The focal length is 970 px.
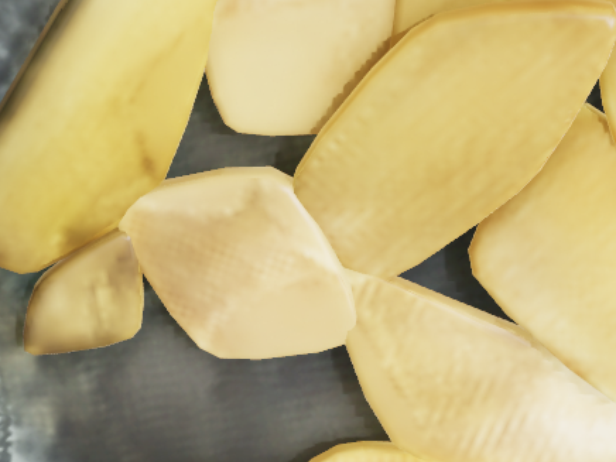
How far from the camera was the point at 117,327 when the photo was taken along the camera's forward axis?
0.182 m

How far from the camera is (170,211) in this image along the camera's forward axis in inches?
6.88

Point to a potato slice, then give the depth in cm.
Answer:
(445,117), 16.0 cm

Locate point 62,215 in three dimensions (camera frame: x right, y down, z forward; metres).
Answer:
(-0.044, -0.003, 0.172)

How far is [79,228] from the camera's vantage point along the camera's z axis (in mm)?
174

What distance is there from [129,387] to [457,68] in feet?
0.298

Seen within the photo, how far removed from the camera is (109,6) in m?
0.154

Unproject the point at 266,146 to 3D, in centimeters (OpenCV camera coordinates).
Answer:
(-0.8, -1.6, 18.1)

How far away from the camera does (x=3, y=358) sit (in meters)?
0.187

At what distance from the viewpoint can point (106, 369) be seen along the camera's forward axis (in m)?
0.193

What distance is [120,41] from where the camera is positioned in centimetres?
15.8

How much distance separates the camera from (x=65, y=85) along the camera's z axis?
0.159m
